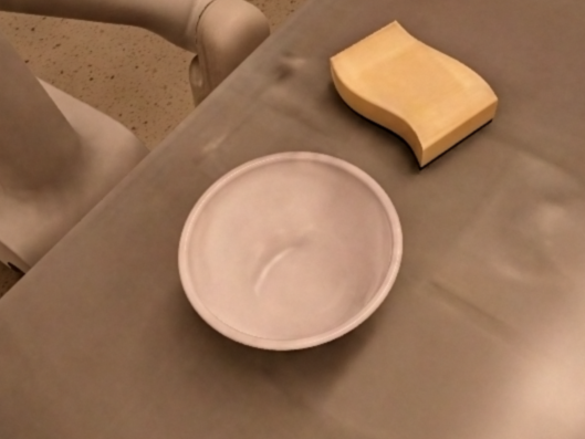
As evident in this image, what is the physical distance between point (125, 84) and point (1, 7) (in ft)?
4.298

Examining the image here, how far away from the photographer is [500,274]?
1.285ft

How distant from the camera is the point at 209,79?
68.7 cm

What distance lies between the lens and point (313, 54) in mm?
521

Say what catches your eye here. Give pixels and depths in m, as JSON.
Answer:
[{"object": "white bowl", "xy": [322, 277], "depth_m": 0.400}, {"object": "yellow sponge", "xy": [385, 62], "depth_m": 0.466}]

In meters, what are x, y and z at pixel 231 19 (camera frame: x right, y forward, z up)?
(-0.063, 0.638, 0.209)

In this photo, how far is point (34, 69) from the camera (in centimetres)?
186.2

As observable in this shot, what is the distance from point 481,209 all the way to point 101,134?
1.042 metres

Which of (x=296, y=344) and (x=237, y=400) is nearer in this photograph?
(x=296, y=344)

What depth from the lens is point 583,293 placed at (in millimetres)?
378

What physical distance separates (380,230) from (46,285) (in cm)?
24.1

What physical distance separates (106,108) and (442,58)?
4.711 ft

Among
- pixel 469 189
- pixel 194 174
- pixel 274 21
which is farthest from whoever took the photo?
pixel 274 21

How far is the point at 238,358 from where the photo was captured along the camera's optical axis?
38.5 cm

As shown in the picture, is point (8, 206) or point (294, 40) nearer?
point (294, 40)

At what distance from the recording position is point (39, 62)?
6.152 feet

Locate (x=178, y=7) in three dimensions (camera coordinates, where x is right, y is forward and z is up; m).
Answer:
(-0.120, 0.643, 0.223)

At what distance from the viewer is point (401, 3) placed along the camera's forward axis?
54.1 centimetres
